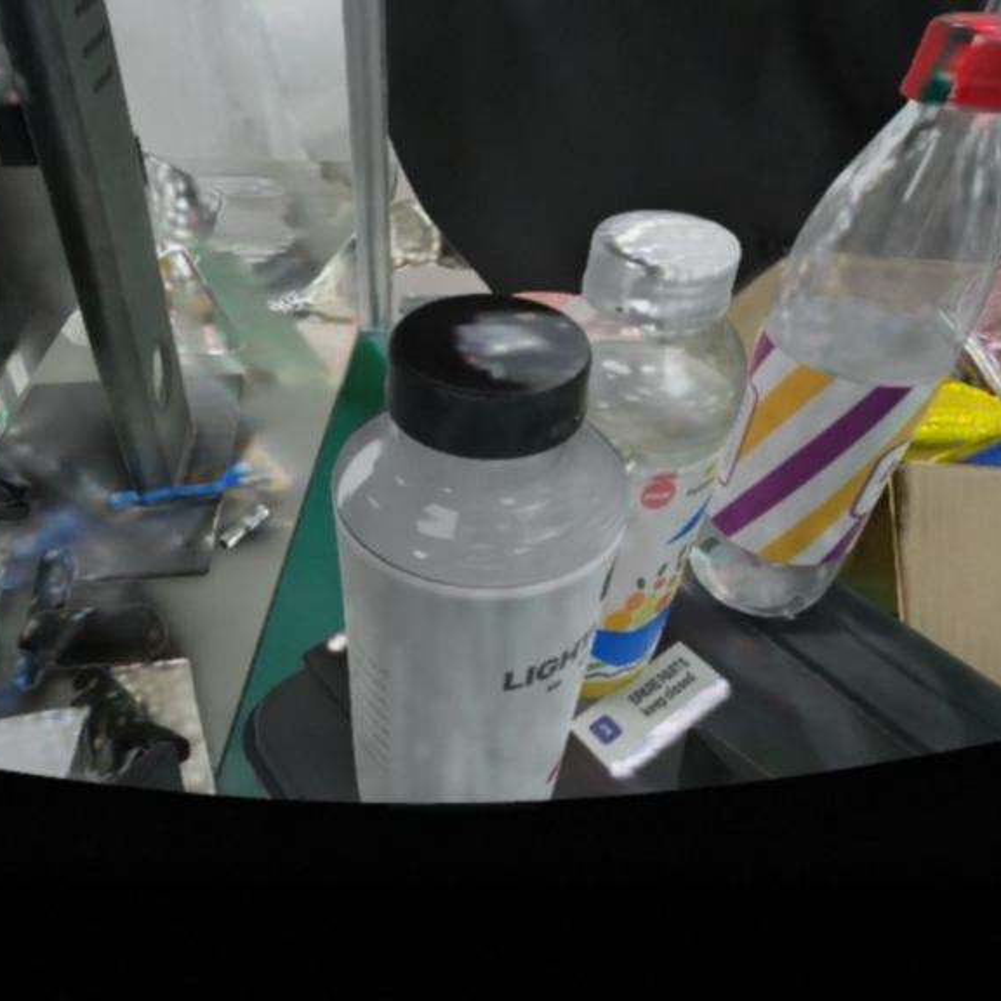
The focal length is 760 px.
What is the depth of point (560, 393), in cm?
13.9
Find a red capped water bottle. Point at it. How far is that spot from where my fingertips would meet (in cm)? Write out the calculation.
Where the fingertips would meet: pixel (431, 761), depth ≈ 13.5 cm
Red capped water bottle: pixel (881, 244), depth ≈ 22.8 cm
Ahead = object depth - fingertip depth = 22.8 - 13.5 = 9.3 cm
Right of the fingertips ≈ 13.6 cm
Down from the fingertips ≈ -12.3 cm
Total distance = √(ahead² + right² + down²) = √(9.3² + 13.6² + (-12.3)²) = 20.6 cm
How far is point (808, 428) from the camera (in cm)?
26.7
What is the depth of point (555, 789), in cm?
27.9
